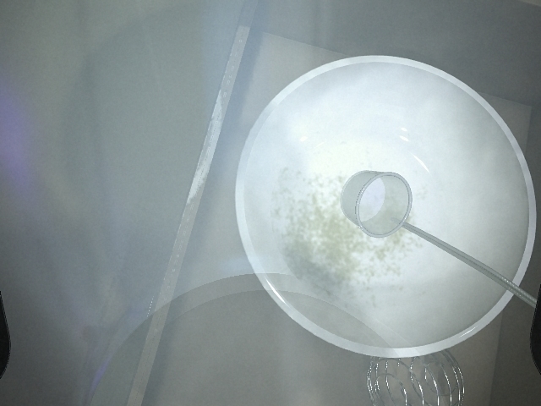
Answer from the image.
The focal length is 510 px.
**Question:** What distance separates the spot at pixel (1, 353) from the camera?
1: 70 mm
2: 34 mm
3: 8 mm
4: 17 mm
**Answer:** 1

**Question:** Give me the depth of the spot at pixel (534, 356).
1: 33 mm
2: 71 mm
3: 15 mm
**Answer:** 2

**Question:** Give me the range from the camera to the spot at pixel (8, 339).
1: 103 mm
2: 72 mm
**Answer:** 2

**Question:** Can you tell how far the spot at pixel (533, 345) is from the camera?
1: 106 mm
2: 71 mm
3: 158 mm
**Answer:** 2

